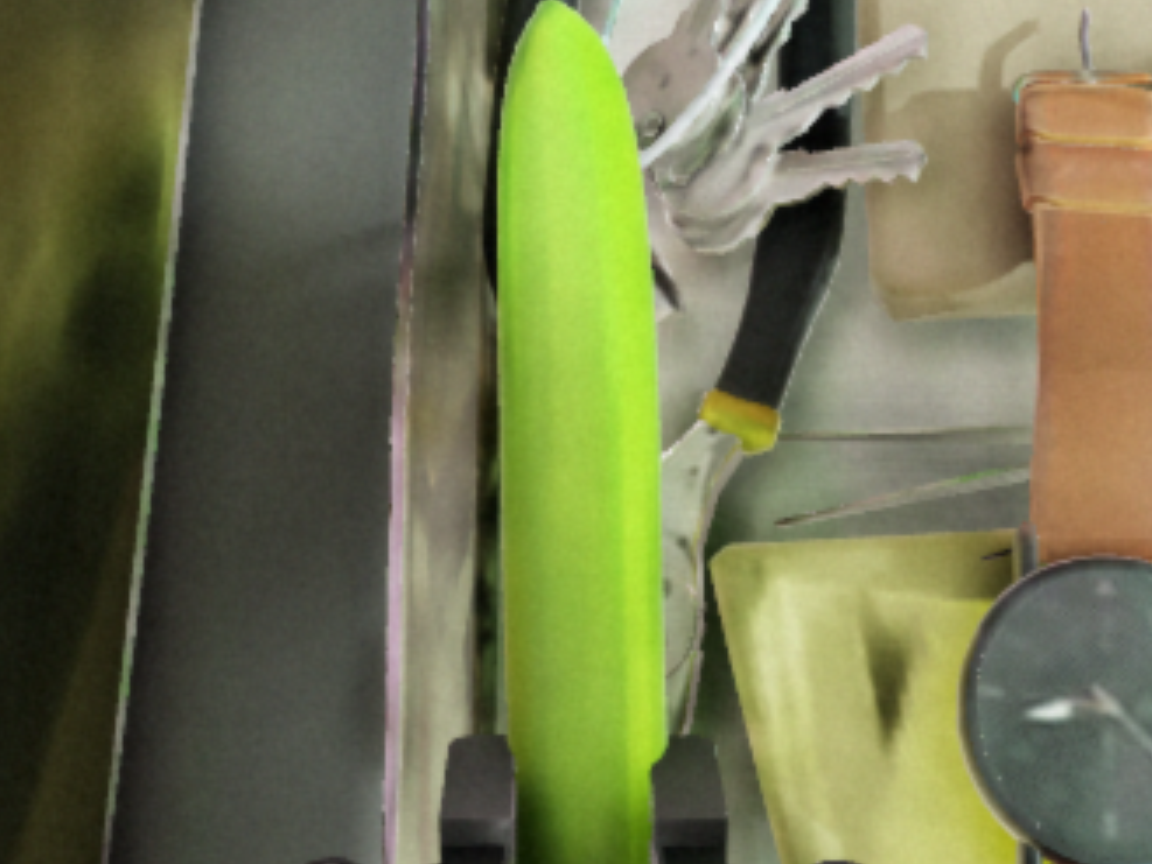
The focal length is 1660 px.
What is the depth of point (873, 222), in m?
0.260
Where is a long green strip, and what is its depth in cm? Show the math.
Position in the image: (547, 124)
Opposite edges: (501, 495), (661, 492)
Size in pixels = √((661 − 501)² + (495 − 492)²) = 160 px
Real size ≈ 1.9 cm
Depth = focal length × real size ÷ size in pixels = 1660 × 1.9 ÷ 160 = 19.7 cm
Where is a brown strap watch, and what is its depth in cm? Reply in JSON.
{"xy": [1104, 655], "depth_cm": 22.2}
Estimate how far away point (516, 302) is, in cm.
19.7
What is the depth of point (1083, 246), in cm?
23.7
